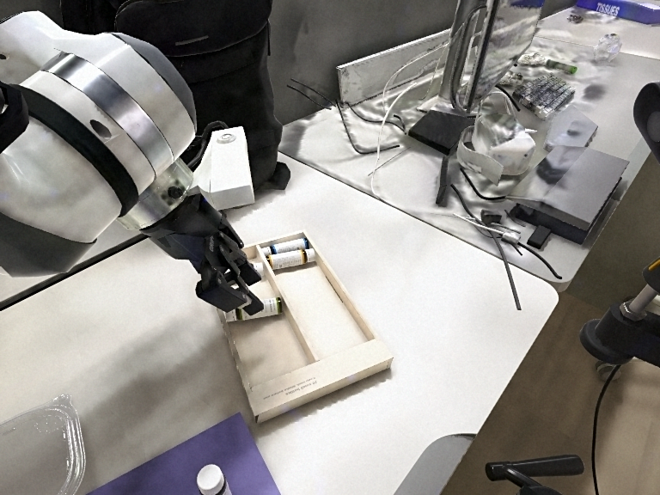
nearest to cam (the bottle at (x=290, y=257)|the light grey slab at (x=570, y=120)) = bottle
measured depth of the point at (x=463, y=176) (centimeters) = 90.0
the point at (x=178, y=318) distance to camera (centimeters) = 57.9
